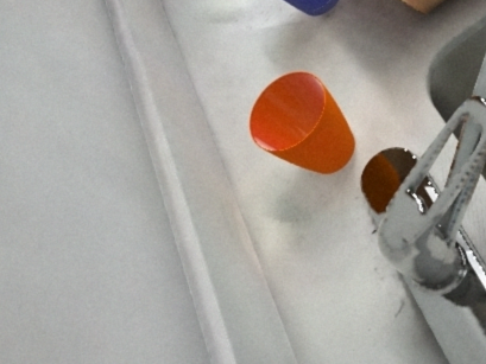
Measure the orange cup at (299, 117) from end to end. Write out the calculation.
Physical size ≈ 9.7 cm
Edge pixels: (258, 97), (355, 145)
Size in pixels = √((355 − 258)² + (145 − 97)²) = 108 px
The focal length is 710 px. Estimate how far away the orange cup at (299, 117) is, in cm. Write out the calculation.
Distance = focal length × physical size ÷ size in pixels = 710 × 9.7 ÷ 108 = 63.8 cm
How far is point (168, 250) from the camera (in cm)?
56.4
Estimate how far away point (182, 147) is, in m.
0.671
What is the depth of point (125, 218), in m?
0.538
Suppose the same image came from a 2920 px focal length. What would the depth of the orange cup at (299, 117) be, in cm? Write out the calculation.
Distance = focal length × physical size ÷ size in pixels = 2920 × 9.7 ÷ 108 = 262.3 cm
